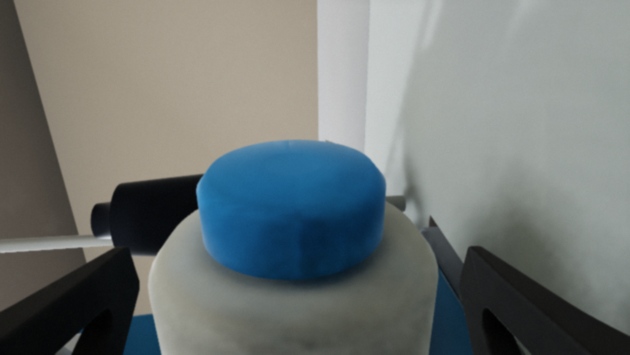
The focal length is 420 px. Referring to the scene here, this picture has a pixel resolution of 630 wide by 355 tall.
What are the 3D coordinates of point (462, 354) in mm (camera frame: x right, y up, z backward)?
(54, -65, -154)

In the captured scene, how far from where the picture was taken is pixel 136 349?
0.520 ft

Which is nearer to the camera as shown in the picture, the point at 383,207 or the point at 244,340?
the point at 244,340

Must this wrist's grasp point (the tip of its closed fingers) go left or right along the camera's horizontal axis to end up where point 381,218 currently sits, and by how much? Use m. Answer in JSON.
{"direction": "right", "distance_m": 0.025}

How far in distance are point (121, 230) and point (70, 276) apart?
19.2cm

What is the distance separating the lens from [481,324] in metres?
0.094

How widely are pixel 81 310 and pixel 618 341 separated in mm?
93

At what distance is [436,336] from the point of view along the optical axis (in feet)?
0.534

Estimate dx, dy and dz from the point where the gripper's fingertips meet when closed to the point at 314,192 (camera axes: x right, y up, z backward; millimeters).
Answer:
(4, 18, -12)

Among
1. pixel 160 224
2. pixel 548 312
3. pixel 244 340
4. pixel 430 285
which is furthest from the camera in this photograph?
pixel 160 224

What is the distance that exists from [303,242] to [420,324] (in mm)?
43

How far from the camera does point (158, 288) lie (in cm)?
12.8

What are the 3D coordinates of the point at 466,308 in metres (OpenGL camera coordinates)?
(0.038, -0.032, -0.104)

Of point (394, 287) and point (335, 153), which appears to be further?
point (335, 153)

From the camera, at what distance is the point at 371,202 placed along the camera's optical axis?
122mm

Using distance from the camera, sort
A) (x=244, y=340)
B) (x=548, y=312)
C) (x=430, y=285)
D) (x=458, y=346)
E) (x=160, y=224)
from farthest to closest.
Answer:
(x=160, y=224) > (x=458, y=346) > (x=430, y=285) > (x=244, y=340) > (x=548, y=312)

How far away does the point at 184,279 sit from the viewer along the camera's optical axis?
0.410 ft

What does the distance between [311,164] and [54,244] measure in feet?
1.121

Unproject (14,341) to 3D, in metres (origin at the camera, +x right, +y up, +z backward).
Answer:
(-0.047, -0.025, -0.065)

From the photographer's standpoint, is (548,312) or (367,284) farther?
(367,284)

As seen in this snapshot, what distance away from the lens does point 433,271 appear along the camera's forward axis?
136 mm

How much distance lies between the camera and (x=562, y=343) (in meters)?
0.066

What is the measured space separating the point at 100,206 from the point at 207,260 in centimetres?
18.0

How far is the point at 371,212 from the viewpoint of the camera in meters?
0.122

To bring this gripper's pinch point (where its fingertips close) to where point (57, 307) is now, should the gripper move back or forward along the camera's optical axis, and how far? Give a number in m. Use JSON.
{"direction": "back", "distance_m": 0.031}

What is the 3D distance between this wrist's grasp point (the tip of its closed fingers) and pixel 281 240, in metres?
0.010

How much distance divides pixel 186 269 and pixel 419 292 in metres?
0.071
